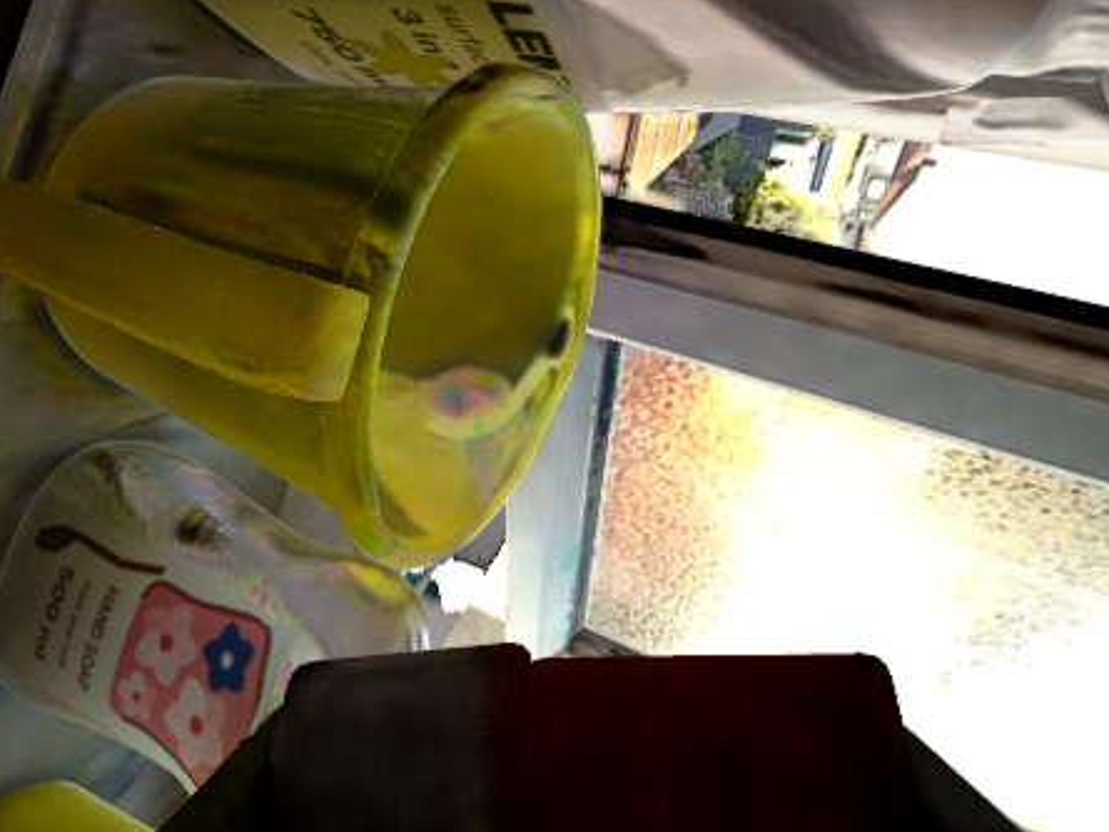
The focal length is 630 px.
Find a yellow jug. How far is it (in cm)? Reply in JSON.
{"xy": [218, 287], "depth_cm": 11.1}
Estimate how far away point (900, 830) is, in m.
0.07
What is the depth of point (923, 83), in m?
0.14
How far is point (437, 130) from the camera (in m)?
0.13
